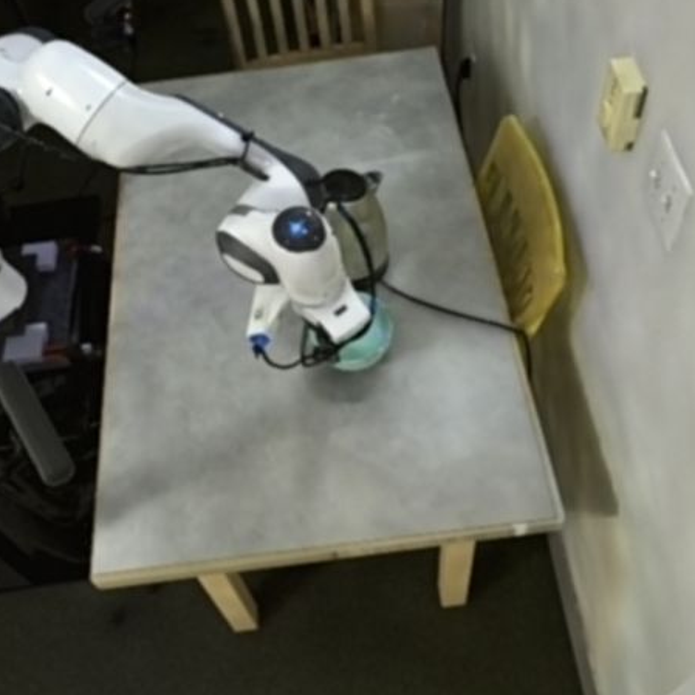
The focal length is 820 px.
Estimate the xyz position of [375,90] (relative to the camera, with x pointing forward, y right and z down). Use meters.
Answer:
(1.885, 0.064, -0.598)

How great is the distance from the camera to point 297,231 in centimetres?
104.3

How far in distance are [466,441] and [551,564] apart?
2.605 ft

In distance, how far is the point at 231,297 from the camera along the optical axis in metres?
1.59

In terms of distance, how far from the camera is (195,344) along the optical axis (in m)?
1.53

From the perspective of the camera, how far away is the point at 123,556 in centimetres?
132.2

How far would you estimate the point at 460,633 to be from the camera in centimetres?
195.4

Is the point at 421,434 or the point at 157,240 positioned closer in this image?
the point at 421,434

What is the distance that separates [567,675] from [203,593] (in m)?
0.87

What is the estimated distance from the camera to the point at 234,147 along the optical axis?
112.1 cm

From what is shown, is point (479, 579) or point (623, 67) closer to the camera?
point (623, 67)

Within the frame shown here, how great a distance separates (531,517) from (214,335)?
2.152 feet

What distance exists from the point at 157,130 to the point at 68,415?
0.65 meters

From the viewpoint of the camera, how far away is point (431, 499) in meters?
1.34

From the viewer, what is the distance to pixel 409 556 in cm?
206.1

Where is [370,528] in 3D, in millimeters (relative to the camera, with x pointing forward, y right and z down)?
(1318, 37, 286)

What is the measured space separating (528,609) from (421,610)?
25.1 centimetres

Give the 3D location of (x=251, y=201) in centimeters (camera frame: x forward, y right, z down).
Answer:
(111.4, -13.1, -20.0)

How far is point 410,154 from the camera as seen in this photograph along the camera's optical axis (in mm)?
1764

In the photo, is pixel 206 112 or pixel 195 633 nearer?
pixel 206 112

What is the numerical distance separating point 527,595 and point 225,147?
136.1 centimetres

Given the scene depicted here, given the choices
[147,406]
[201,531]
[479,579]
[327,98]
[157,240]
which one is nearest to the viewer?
[201,531]

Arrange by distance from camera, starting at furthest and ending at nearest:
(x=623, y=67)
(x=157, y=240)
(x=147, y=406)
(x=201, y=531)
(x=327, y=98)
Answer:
(x=327, y=98), (x=157, y=240), (x=147, y=406), (x=201, y=531), (x=623, y=67)
